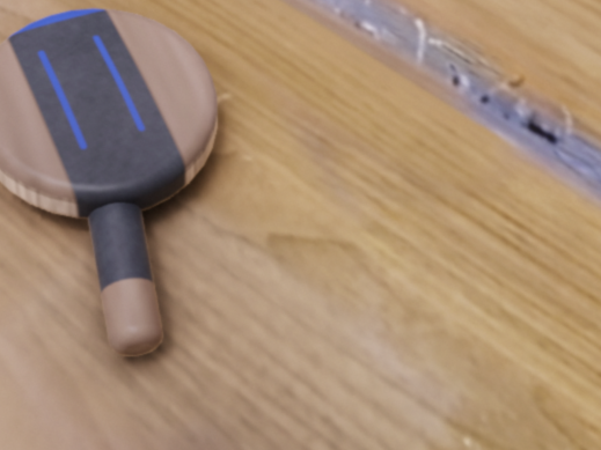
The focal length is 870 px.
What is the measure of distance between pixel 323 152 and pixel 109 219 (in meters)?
0.075

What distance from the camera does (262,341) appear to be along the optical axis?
0.236 metres

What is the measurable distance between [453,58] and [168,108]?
0.108 metres

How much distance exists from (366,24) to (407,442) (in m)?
0.145

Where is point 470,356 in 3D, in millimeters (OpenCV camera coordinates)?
(46, 36, 245)

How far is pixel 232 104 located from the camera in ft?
0.904

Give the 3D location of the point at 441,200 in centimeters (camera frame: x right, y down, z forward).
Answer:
(4.2, -0.7, 27.0)

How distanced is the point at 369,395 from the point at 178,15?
0.142 m

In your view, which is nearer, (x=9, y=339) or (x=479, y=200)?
(x=9, y=339)

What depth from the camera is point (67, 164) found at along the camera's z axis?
231mm

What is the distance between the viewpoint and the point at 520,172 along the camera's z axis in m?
0.280

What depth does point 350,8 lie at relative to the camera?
0.305 meters

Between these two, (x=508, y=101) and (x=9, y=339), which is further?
(x=508, y=101)

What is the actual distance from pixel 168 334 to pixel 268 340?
27mm

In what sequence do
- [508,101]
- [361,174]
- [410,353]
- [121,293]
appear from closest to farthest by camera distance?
[121,293] < [410,353] < [361,174] < [508,101]

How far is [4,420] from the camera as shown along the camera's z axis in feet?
0.701

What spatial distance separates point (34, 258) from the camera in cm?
23.7

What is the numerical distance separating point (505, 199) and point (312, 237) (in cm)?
6.3

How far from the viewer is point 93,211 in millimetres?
233

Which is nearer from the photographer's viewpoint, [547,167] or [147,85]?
[147,85]

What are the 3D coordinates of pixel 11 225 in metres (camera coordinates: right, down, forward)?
(-0.082, 0.000, 0.241)

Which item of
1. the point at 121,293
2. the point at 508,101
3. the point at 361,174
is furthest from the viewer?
the point at 508,101

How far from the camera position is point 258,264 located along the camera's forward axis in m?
0.248
